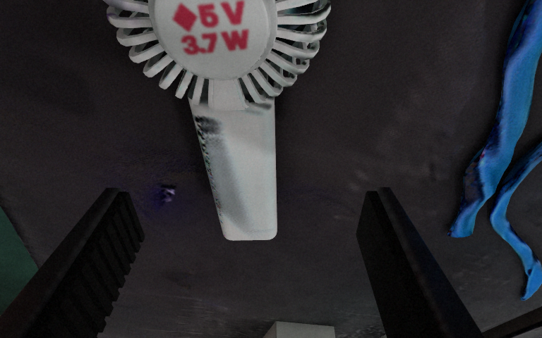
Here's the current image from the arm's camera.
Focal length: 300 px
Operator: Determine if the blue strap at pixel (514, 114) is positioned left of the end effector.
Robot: no
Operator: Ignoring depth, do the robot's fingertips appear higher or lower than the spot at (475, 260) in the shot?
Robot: higher
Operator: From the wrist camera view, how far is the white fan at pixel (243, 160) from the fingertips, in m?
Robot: 0.014 m
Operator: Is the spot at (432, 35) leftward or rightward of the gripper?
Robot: right
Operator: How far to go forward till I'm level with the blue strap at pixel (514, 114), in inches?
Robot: 1.4 in
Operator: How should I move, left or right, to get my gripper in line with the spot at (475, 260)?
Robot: right
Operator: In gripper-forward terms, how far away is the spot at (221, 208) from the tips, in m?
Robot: 0.017 m
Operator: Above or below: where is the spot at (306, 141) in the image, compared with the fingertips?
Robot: above
